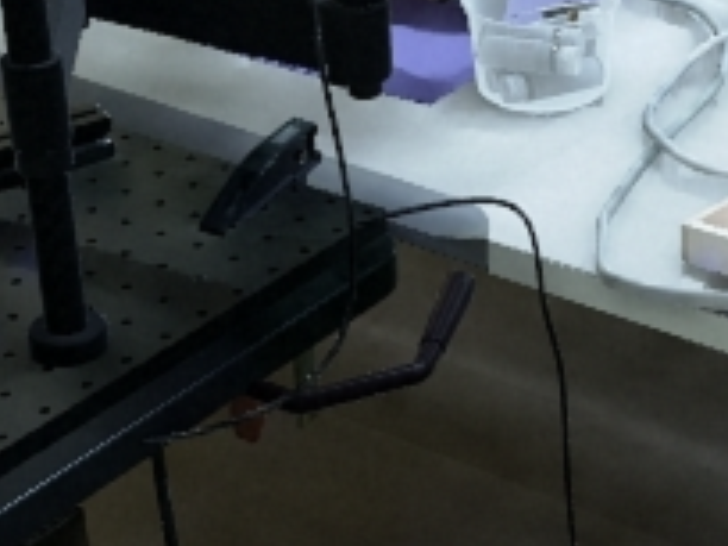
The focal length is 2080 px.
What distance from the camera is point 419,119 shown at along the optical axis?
1512 mm

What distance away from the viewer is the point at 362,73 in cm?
116.2

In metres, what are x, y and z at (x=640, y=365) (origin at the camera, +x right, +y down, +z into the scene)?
(0.338, 0.115, 2.544)

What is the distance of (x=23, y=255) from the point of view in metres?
1.29

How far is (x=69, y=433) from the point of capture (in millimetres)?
1143

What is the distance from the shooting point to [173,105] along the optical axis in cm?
155.5

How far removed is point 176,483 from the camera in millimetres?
2396

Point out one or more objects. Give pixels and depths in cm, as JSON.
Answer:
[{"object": "clear tub", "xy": [512, 69], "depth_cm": 149.2}]

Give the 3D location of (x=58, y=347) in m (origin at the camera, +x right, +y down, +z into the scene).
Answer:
(-0.164, 0.040, 1.169)

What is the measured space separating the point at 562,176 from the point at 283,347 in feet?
0.93

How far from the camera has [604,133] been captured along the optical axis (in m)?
1.48

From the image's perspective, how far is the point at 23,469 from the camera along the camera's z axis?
3.663 feet
